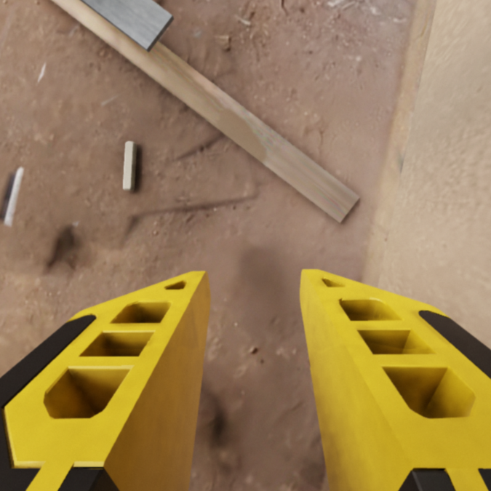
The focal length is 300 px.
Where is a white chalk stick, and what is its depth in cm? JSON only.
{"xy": [127, 178], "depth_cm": 21.0}
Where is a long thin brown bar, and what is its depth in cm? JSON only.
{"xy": [178, 70], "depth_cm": 21.3}
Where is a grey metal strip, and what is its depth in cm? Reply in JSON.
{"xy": [140, 19], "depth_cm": 16.3}
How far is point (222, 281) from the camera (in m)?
0.214
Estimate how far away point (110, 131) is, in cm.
21.6
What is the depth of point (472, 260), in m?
0.134
